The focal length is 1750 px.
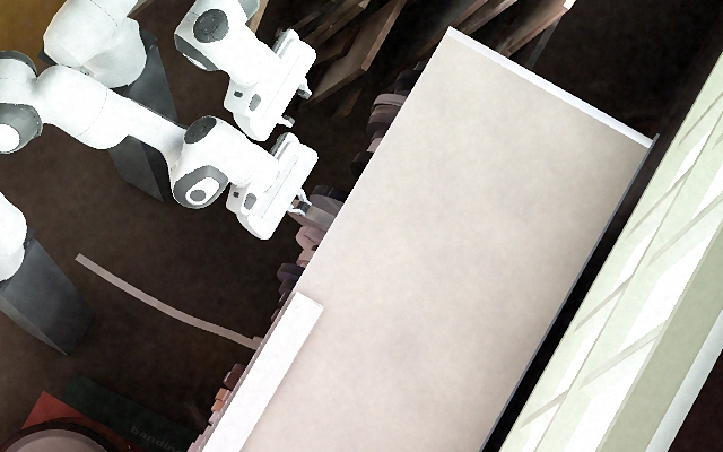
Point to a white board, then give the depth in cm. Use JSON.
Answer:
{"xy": [250, 403], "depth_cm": 318.6}

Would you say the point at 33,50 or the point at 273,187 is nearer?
the point at 273,187

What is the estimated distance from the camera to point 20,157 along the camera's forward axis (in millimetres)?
4910

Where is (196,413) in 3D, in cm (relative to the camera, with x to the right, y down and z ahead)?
(-45.1, 50.9, 477.4)

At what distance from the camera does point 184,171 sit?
3.319m

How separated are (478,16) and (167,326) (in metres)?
1.395

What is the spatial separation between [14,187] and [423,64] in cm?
172.8

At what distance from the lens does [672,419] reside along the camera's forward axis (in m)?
1.685

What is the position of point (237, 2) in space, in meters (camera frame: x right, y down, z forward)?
(-0.224, -0.404, 3.170)

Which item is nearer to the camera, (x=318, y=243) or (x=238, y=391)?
(x=238, y=391)

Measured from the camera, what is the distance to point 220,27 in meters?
3.076

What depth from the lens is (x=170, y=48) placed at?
498.4 centimetres

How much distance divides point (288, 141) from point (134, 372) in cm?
158.0

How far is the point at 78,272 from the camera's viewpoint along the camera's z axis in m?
4.851

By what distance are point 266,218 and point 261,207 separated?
24 mm

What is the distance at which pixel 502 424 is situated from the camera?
4257 millimetres

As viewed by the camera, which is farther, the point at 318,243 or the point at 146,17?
the point at 146,17

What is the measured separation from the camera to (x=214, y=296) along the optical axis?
4.850m
